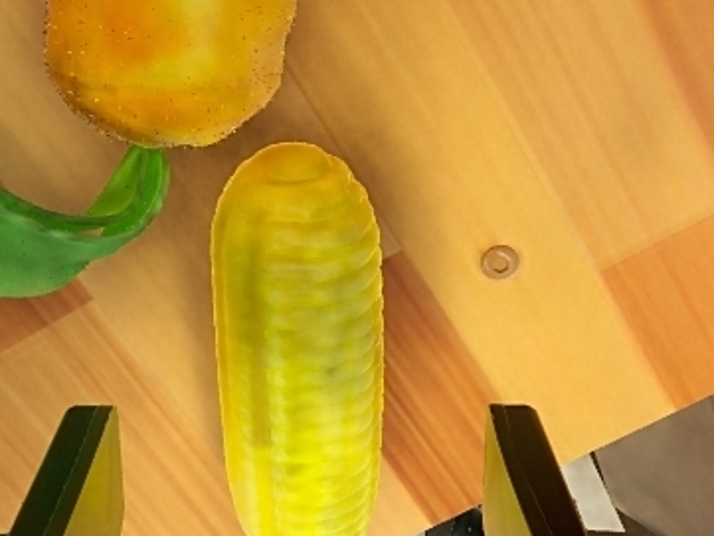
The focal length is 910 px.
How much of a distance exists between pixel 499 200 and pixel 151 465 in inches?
3.78

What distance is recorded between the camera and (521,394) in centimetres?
20.1

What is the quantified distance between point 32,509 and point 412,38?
0.10 metres

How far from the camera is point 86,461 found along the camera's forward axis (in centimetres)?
12.5

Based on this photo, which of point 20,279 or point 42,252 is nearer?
point 42,252

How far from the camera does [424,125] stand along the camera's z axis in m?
0.17

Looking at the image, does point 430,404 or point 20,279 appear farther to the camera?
point 430,404

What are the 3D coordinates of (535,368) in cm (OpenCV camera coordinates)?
(3.7, 2.1, 19.8)

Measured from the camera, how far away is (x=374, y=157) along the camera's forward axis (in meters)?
0.17

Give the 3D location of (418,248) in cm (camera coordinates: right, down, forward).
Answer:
(1.2, -0.4, 18.3)

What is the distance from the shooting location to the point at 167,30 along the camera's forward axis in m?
0.12

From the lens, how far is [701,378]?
0.658 ft

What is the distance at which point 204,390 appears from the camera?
0.20m

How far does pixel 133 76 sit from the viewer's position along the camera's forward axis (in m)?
0.12

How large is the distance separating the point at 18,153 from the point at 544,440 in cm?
10.8

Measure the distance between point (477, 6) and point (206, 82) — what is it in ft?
0.19

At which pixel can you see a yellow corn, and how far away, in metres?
[317, 481], 0.169 metres
